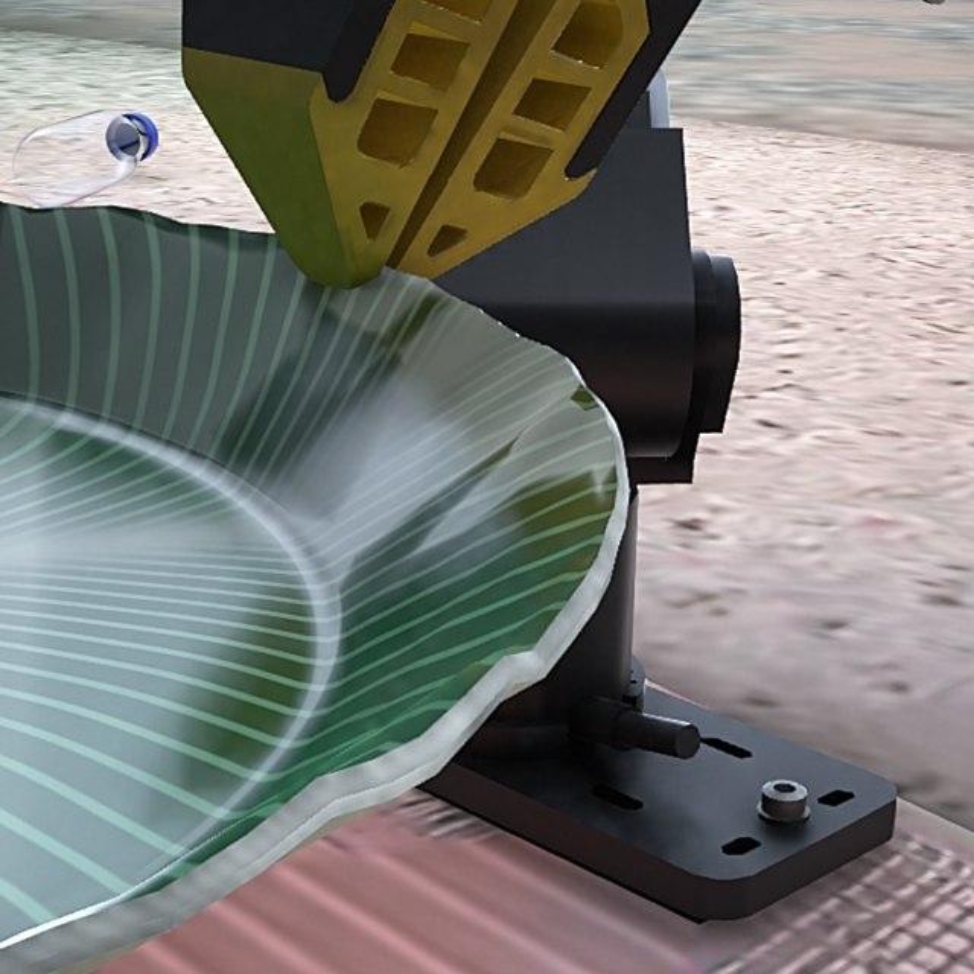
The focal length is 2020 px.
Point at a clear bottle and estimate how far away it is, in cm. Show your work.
Location: (47, 177)
Edges: (68, 118), (93, 194)
Size in the image = sqrt((93 - 68)^2 + (194 - 118)^2) = 80 px
Physical size: about 5.3 cm
Distance from the camera = focal length * physical size / size in the image = 2020 * 5.3 / 80 = 133.8 cm
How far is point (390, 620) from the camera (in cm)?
22.0
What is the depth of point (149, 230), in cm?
33.8
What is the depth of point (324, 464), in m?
0.272
